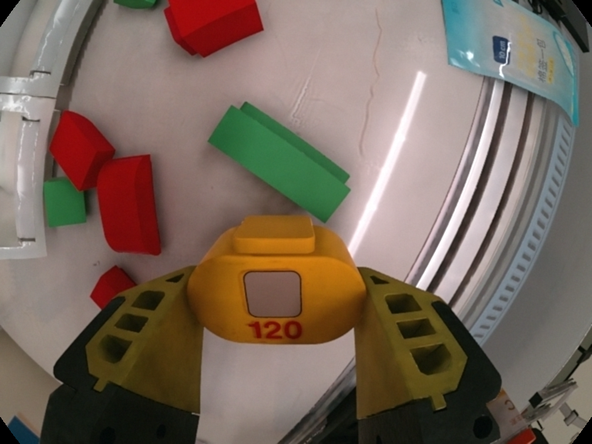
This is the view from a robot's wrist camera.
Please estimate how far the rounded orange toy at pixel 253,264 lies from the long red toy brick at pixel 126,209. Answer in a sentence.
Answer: Taking depth into account, the rounded orange toy at pixel 253,264 and the long red toy brick at pixel 126,209 are 9.4 centimetres apart.
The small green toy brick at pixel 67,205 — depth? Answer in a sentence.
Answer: Relative to the camera, the small green toy brick at pixel 67,205 sits at a depth of 11.6 centimetres.
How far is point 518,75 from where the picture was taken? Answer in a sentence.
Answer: Seen from the camera, point 518,75 lies at a depth of 10.0 centimetres.
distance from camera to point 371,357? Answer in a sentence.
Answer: The photo places point 371,357 at a depth of 6.7 centimetres.
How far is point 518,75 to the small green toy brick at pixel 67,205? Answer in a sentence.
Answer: The small green toy brick at pixel 67,205 lies at a distance from point 518,75 of about 33.2 centimetres.
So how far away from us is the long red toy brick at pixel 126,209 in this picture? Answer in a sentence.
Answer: The photo places the long red toy brick at pixel 126,209 at a depth of 11.5 centimetres.
